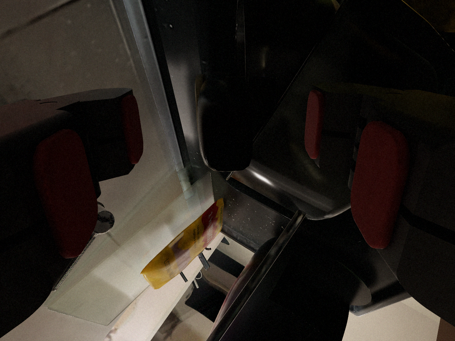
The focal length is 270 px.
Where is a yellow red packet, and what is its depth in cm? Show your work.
Position in the image: (205, 227)
Opposite edges: (148, 282), (223, 211)
Apparent span = sqrt((223 - 148)^2 + (282 - 211)^2) = 103 px
Actual span: about 23.6 cm
Distance from the camera = focal length * actual span / apparent span = 270 * 23.6 / 103 = 61.9 cm
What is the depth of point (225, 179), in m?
0.575
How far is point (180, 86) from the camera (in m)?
0.430
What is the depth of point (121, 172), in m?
0.134
